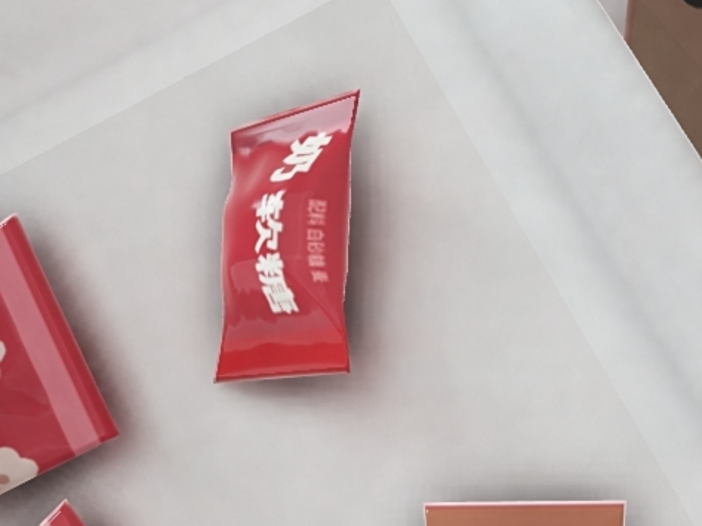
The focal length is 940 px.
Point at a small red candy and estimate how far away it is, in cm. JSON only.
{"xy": [307, 231], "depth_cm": 14.3}
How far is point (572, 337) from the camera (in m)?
0.15
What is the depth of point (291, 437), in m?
0.15
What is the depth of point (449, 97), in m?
0.17
